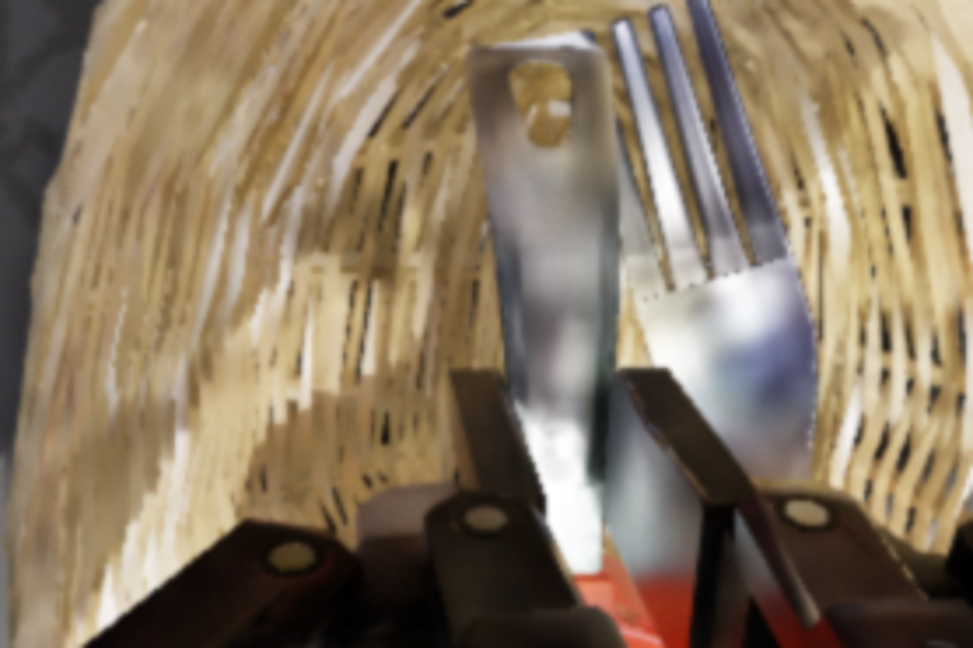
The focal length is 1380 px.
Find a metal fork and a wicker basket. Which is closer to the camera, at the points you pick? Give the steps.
Metal fork: pixel (750, 334), depth ≈ 21.5 cm
Wicker basket: pixel (152, 306), depth ≈ 18.5 cm
Comparison: 18.5 < 21.5
Answer: wicker basket
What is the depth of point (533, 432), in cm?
17.5
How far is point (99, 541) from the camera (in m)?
0.190
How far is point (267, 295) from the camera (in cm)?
21.5
